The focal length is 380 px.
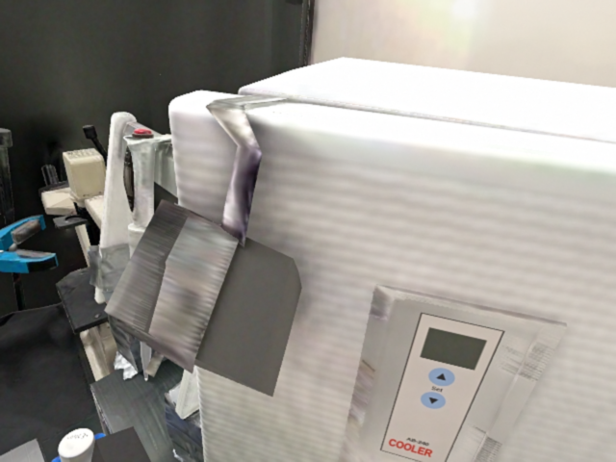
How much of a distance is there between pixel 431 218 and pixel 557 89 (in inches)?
11.67

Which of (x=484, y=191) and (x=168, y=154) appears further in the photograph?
(x=168, y=154)

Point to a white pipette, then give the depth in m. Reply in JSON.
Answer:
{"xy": [140, 156], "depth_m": 0.420}

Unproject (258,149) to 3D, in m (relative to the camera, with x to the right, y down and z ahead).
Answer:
(-0.022, -0.037, 0.170)

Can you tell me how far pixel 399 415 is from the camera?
0.776ft

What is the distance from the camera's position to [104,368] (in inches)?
30.54

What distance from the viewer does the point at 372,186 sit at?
0.575 ft

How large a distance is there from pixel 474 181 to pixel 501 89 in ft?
0.693

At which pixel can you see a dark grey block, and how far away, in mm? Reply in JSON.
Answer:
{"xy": [248, 291], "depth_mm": 163}

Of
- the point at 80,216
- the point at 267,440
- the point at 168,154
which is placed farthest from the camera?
the point at 80,216

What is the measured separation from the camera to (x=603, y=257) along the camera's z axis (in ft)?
0.539

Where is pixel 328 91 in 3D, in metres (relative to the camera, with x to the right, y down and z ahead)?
(0.014, -0.091, 0.246)

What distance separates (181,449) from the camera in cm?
48.9

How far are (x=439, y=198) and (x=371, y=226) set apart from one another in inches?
1.35

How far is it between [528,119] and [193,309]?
212 mm

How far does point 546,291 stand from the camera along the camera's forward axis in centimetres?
17.7

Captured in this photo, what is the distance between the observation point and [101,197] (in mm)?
641

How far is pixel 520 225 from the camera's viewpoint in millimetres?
166

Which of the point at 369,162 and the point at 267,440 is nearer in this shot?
the point at 369,162
